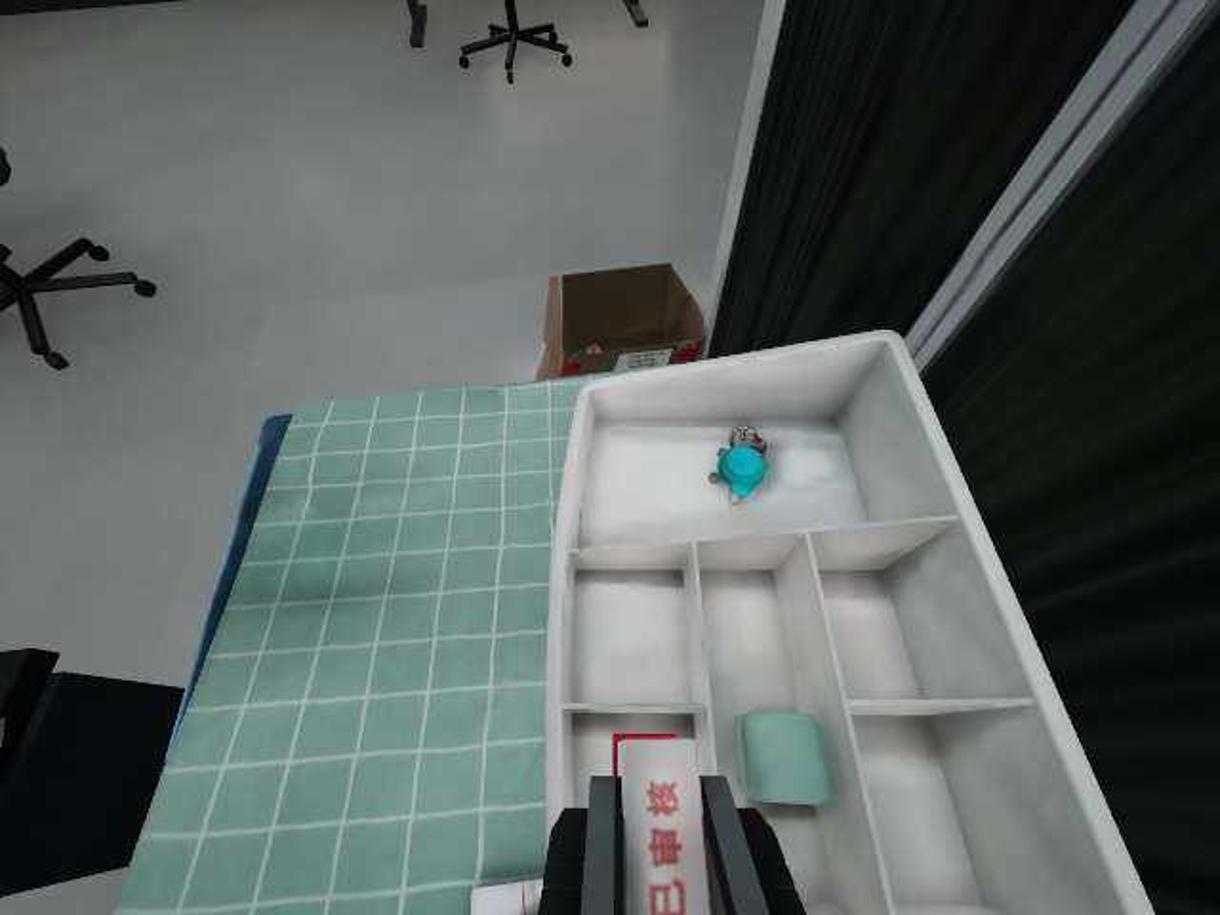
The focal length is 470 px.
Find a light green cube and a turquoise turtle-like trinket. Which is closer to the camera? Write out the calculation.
Light green cube: pixel (788, 757), depth ≈ 15.6 cm
Turquoise turtle-like trinket: pixel (738, 479), depth ≈ 23.1 cm
Comparison: 15.6 < 23.1
Closer to the camera: light green cube
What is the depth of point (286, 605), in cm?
39.7
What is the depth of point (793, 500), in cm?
23.3
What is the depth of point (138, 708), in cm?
43.1
